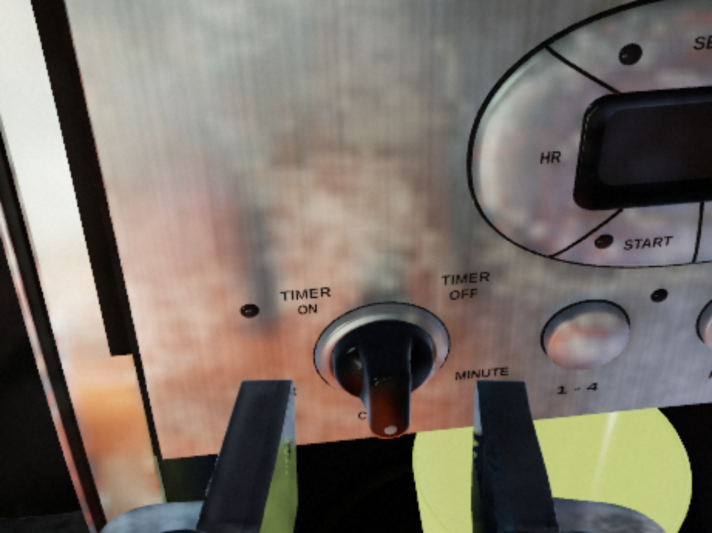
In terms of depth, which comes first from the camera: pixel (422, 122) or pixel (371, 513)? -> pixel (422, 122)
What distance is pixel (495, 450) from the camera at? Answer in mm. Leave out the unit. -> 131
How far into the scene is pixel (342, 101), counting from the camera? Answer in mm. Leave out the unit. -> 129
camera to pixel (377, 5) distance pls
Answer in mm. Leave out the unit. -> 121
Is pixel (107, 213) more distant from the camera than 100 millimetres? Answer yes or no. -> yes
